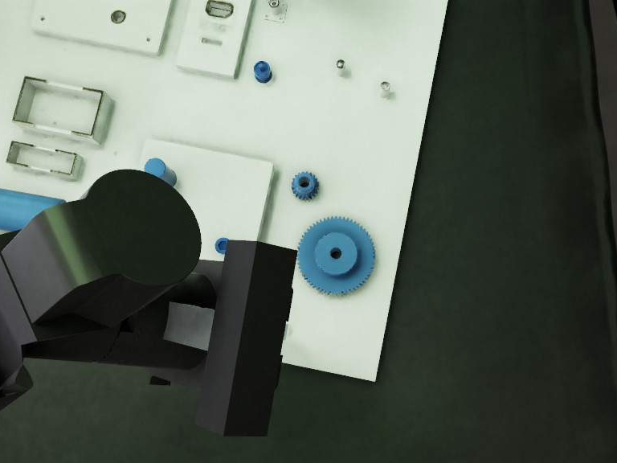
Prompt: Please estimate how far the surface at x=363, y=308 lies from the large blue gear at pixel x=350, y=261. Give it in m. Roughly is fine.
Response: 0.04

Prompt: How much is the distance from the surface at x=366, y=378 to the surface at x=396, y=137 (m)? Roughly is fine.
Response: 0.20

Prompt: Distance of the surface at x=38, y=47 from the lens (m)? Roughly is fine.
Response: 0.62

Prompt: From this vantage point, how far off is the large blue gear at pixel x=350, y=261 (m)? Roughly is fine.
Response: 0.56

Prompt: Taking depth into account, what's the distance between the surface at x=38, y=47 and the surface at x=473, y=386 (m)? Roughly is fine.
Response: 0.45

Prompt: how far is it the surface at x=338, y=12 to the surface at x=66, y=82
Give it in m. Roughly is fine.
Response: 0.23

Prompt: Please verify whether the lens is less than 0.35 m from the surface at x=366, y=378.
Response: Nope.

